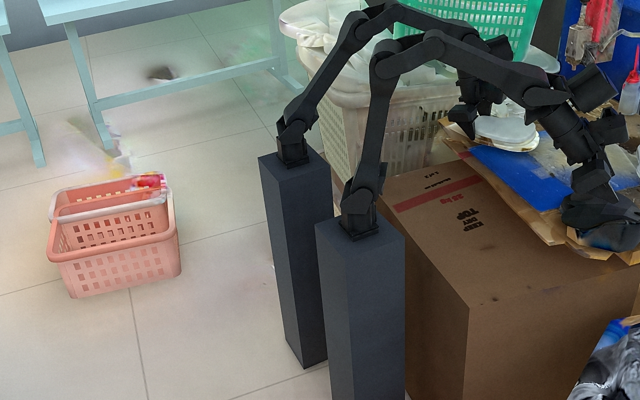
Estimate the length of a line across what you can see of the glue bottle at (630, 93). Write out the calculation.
Actual span ≈ 9.3 cm
Endpoints: (626, 114), (633, 80)
Apparent span = sqrt((633 - 626)^2 + (114 - 80)^2) = 35 px
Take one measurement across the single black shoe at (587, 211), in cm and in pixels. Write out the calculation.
Actual span ≈ 15.1 cm
Endpoints: (561, 215), (636, 206)
Apparent span = sqrt((636 - 561)^2 + (215 - 206)^2) = 76 px
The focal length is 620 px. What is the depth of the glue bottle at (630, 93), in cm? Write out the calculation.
Distance = focal length * actual span / apparent span = 620 * 9.3 / 35 = 164.7 cm
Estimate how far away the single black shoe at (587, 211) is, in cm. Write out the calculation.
Distance = focal length * actual span / apparent span = 620 * 15.1 / 76 = 123.2 cm
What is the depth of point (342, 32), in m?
1.406
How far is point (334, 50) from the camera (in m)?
1.420
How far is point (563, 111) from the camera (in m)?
1.059
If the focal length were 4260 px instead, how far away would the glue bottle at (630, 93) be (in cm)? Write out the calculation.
Distance = focal length * actual span / apparent span = 4260 * 9.3 / 35 = 1131.9 cm
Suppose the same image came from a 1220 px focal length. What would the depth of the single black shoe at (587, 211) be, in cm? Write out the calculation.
Distance = focal length * actual span / apparent span = 1220 * 15.1 / 76 = 242.4 cm
